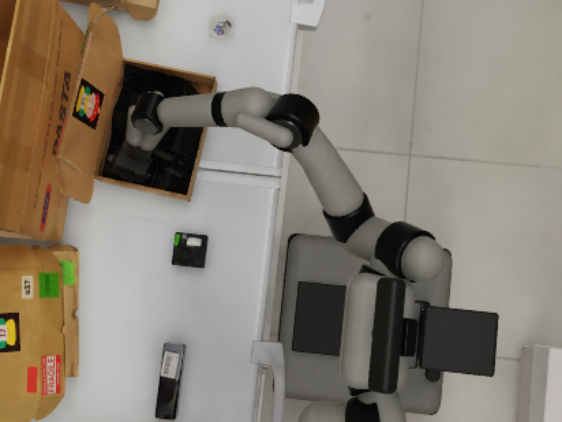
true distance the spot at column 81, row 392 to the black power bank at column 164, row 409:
0.20 metres.
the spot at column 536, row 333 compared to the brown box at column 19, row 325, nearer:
The brown box at column 19, row 325.
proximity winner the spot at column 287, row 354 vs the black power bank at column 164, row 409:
The black power bank at column 164, row 409.
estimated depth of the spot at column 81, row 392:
1.94 metres.
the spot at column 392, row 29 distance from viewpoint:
2.91 metres.
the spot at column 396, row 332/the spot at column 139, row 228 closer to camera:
The spot at column 396, row 332.
